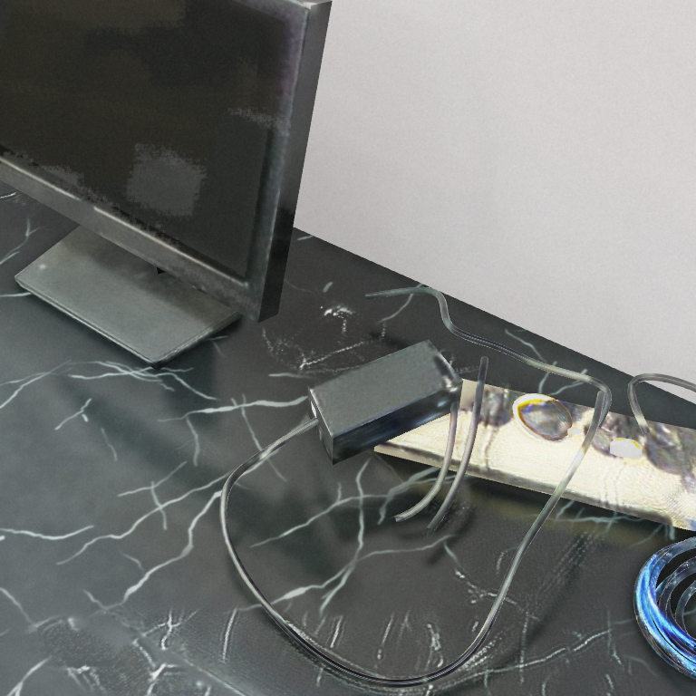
- Distance of the dark gray power adapter @ (390, 402) from the lens (millimeters)?
- About 965 millimetres.
- What's the camera's distance to the spot at (242, 94) (millimeters)?
- About 916 millimetres.
- Let me know the depth of the spot at (693, 584). Give it in millimeters.
- About 902 millimetres.
- Which one's nearer, the spot at (238, 21) or the spot at (9, 52)?
- The spot at (238, 21).
- Please estimate how far the dark gray power adapter @ (390, 402) lies from the blue cable coil @ (646, 606). Give it in millimeters.
- About 218 millimetres.
- Could you estimate how far the blue cable coil @ (646, 606) is from the camera (millimeters)?
- About 905 millimetres.
- How far is the spot at (392, 428) from where the picture was taken (millimeters)?
- About 976 millimetres.
